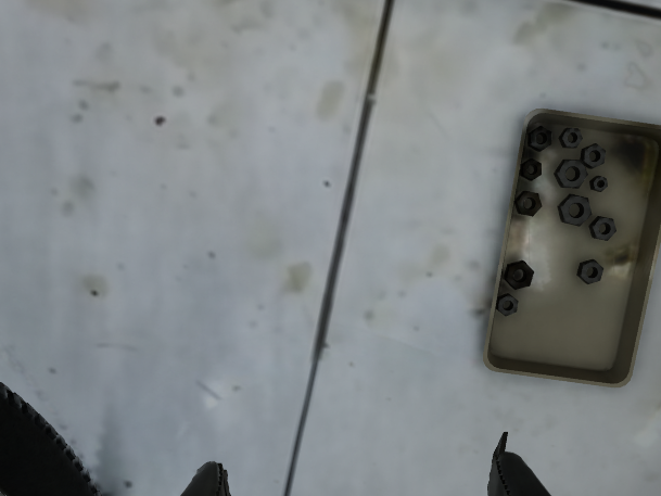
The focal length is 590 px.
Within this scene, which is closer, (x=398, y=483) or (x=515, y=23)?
(x=515, y=23)

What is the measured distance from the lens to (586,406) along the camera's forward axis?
1.303ft

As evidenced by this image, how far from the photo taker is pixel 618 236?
382 mm

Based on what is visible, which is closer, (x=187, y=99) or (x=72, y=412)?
(x=187, y=99)

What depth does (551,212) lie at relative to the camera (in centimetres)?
38.2

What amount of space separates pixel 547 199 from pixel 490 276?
0.063 meters

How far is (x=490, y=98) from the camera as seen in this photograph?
380 millimetres

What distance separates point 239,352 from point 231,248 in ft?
0.236

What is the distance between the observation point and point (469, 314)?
0.395m

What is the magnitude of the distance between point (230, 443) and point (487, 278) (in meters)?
0.212

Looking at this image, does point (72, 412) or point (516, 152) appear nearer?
point (516, 152)

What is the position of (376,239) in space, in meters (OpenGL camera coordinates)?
(0.031, 0.006, -0.393)

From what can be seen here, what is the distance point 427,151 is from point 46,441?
278mm

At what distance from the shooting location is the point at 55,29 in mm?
390

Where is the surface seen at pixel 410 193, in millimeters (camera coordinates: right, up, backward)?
(53, 36, -389)

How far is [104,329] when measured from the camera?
0.409m

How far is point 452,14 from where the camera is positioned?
0.376m

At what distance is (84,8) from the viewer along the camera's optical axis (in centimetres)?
38.8

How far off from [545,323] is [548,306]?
0.040ft

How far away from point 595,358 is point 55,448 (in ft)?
1.107

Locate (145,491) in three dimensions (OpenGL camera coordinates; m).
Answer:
(-0.131, -0.173, -0.420)
